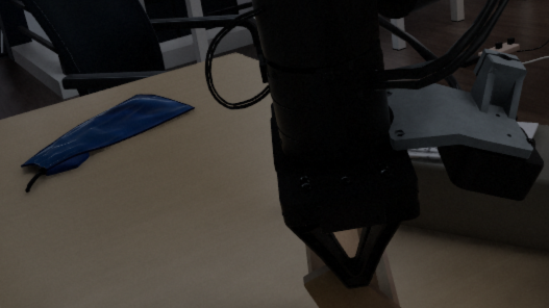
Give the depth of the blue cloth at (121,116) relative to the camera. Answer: 1095 mm
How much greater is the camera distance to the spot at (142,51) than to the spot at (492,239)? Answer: 1513 mm
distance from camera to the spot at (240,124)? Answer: 1019 mm
